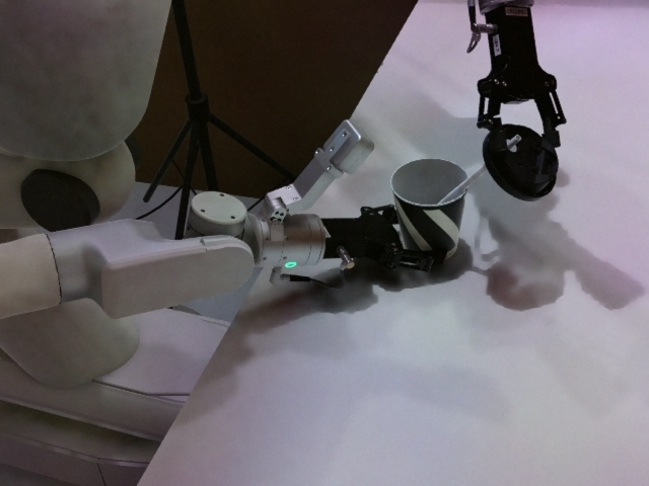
[request] Camera distance of the long thin white tube at column 466, row 182? Tell me briefly.
[reply] Somewhere near 42.3 inches.
[request] Pick the nearer of the spot at pixel column 15, row 471 and the spot at pixel column 546, row 145. Answer in a sentence.
[reply] It's the spot at pixel column 546, row 145.
[request] What's the camera depth reading for the spot at pixel column 472, row 321? Tell me briefly.
[reply] Around 41.8 inches.
[request] Let me know the depth of the spot at pixel column 166, row 100. Answer in a sentence.
[reply] Its depth is about 87.7 inches.
[request] depth from camera for the spot at pixel column 276, row 381
Answer in a sentence.
[reply] I'd estimate 40.1 inches.
[request] How far from the camera would you say the spot at pixel column 25, row 243 is? Tell me briefly.
[reply] Approximately 37.1 inches.
[request] Does the spot at pixel column 453, row 392 fall at a range of less than 60 inches from the camera?
[reply] Yes
